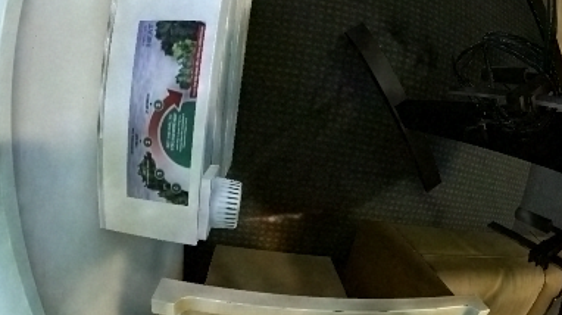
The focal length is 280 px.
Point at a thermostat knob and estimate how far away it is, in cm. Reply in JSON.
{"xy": [219, 203], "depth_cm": 32.4}
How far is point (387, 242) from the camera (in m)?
0.729
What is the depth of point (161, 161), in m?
0.300
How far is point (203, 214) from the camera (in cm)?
32.3
